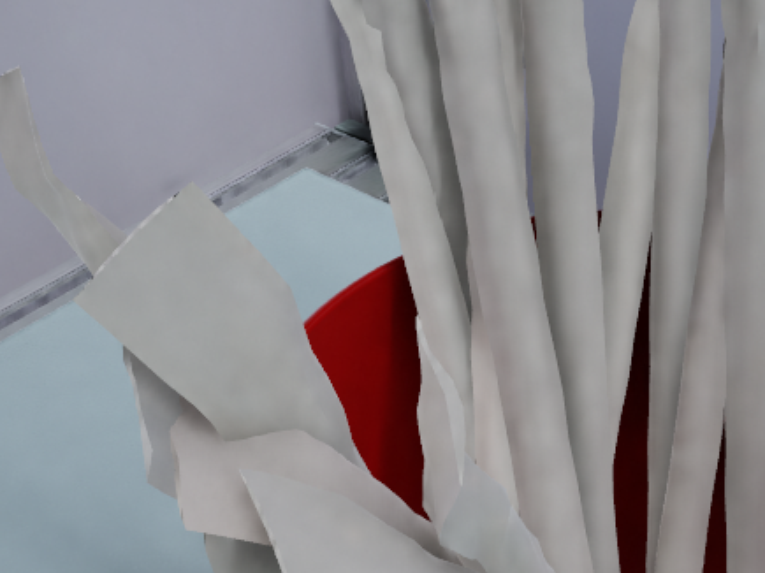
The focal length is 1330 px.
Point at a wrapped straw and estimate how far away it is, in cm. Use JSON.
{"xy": [517, 276], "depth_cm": 20.6}
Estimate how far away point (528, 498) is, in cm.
21.3
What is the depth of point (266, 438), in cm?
10.7
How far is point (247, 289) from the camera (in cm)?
10.3
